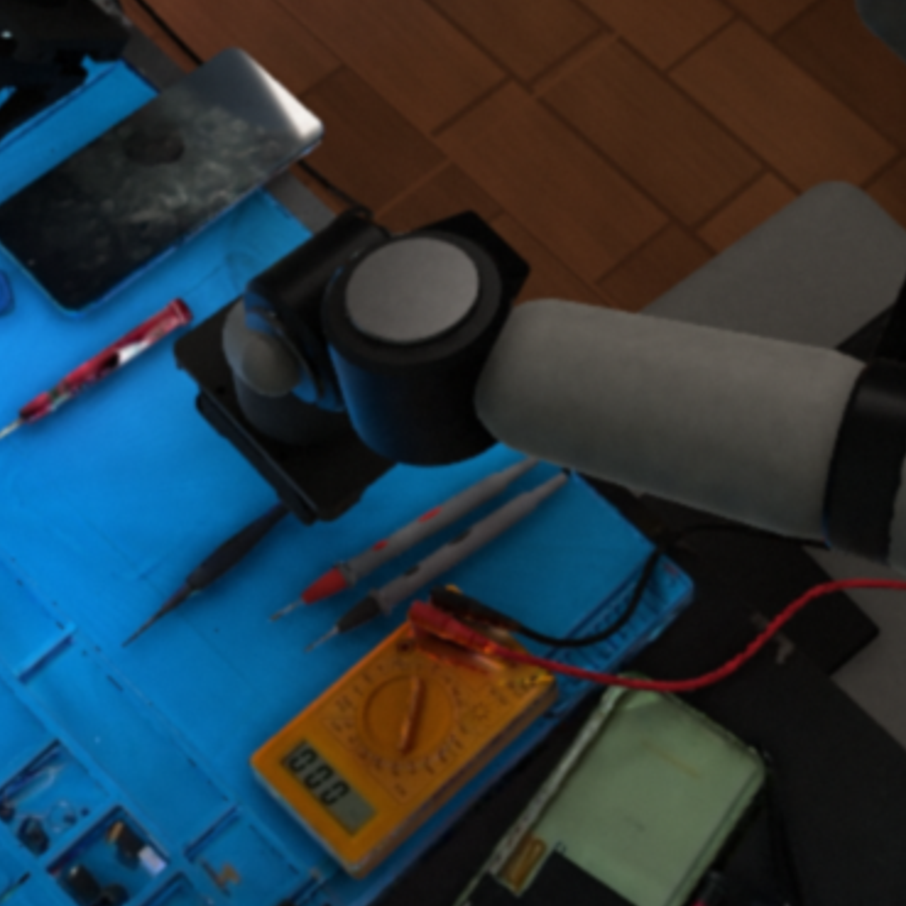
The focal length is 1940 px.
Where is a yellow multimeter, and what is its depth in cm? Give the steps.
Pixel: (402, 735)
Endpoints: (299, 823), (518, 619)
Apparent span = √((518 - 299)² + (823 - 619)²) = 299 px
Real span ≈ 12.4 cm
Distance = focal length · real span / apparent span = 1940 · 12.4 / 299 = 80.5 cm
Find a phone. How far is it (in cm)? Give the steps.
Pixel: (84, 228)
Endpoints: (24, 272), (281, 85)
Apparent span = √((281 - 24)² + (272 - 85)²) = 318 px
Real span ≈ 16.1 cm
Distance = focal length · real span / apparent span = 1940 · 16.1 / 318 = 98.2 cm
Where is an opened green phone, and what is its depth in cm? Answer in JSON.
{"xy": [681, 787], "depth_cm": 84.7}
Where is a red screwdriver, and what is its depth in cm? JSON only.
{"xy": [157, 331], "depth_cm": 92.0}
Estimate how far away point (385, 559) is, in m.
0.878
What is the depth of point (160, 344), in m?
0.927
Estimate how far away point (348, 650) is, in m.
0.864
